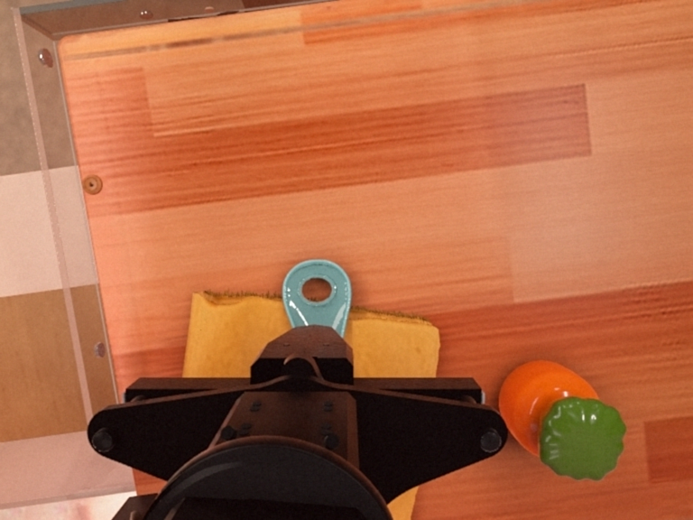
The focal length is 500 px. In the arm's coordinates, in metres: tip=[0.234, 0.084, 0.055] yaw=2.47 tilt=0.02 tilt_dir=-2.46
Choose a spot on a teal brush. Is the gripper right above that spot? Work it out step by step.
Teal brush: at (310, 314)
Where the gripper would land: (318, 338)
Gap right in the image ≈ -0.004 m
Gap up in the image ≈ 0.011 m
Image right, in the arm's axes = (cos(yaw), sin(yaw)) = (cos(2.47), sin(2.47)) = (-0.783, 0.622)
Image up, in the arm's axes = (-sin(yaw), cos(yaw)) = (-0.622, -0.783)
Move = gap right × image right + gap up × image up = -0.004 × (-0.783, 0.622) + 0.011 × (-0.622, -0.783) = (-0.004, -0.011) m
Target = tip + move = (0.234, 0.084) + (-0.004, -0.011) = (0.230, 0.073) m
Distance to move = √((-0.004)² + (-0.011)²) = 0.012 m
Lined up (within 0.02 m)? 0.012 < 0.02, so yes
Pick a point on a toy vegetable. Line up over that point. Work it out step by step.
Toy vegetable: at (528, 406)
Where the gripper would land: (318, 338)
Gap right in the image ≈ 0.086 m
Gap up in the image ≈ -0.023 m
Image right, in the arm's axes = (cos(yaw), sin(yaw)) = (cos(2.47), sin(2.47)) = (-0.783, 0.622)
Image up, in the arm's axes = (-sin(yaw), cos(yaw)) = (-0.622, -0.783)
Move = gap right × image right + gap up × image up = 0.086 × (-0.783, 0.622) + (-0.023) × (-0.622, -0.783) = (-0.053, 0.072) m
Target = tip + move = (0.234, 0.084) + (-0.053, 0.072) = (0.181, 0.156) m
Distance to move = √((-0.053)² + 0.072²) = 0.089 m
Lined up to begin with (within 0.02 m)? 0.089 ≥ 0.02, so no
